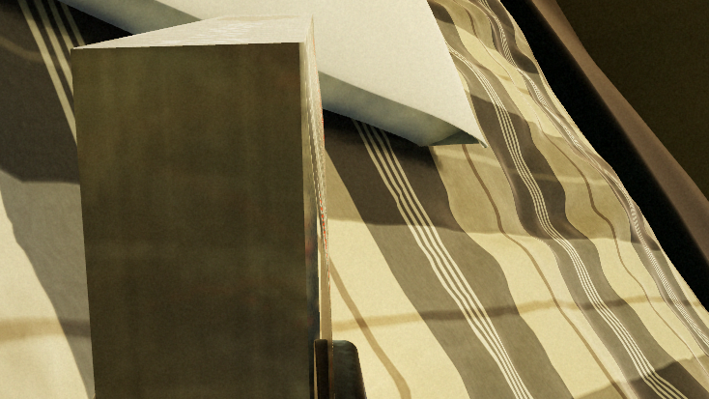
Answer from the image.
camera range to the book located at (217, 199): 99 mm
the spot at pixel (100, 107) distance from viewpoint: 96 mm
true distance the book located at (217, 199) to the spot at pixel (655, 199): 1961 mm
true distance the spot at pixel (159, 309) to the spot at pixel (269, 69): 28 mm
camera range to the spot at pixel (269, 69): 96 mm
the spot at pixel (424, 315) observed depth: 621 mm
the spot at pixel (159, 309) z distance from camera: 101 mm
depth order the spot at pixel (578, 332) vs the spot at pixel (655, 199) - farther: The spot at pixel (655, 199)
